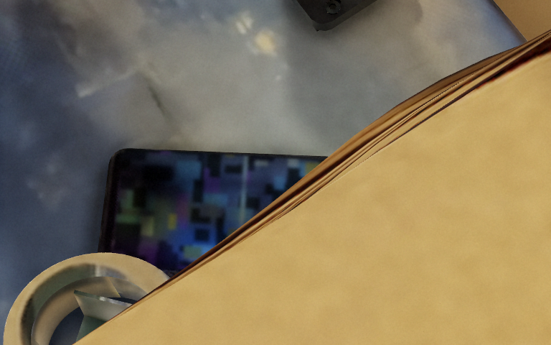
The surface at <526, 218> sits 98.9 cm from the camera.
Seen from the camera, the surface at <509, 238> lies at a depth of 98.5 cm.
From where the picture was taken, the surface at <309, 12> is about 127.3 cm away.
The surface at <117, 182> appears at a camera distance of 125.1 cm.
